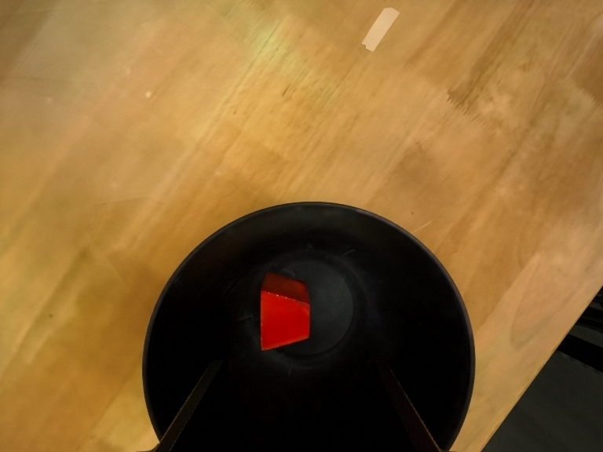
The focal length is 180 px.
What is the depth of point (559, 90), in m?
0.160
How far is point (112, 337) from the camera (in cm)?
15.5
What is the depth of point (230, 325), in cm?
14.4
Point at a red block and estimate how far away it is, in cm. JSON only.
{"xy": [275, 316], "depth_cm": 11.3}
